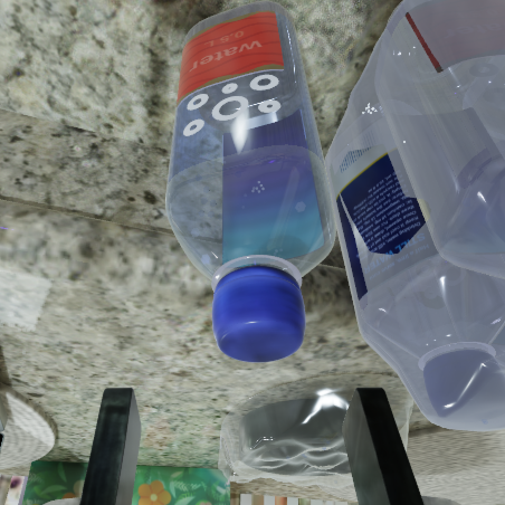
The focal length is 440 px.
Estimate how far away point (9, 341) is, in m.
0.28
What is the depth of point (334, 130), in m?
0.28
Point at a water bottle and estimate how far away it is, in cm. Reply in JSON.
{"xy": [277, 174], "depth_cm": 14.5}
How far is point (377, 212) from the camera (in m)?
0.23
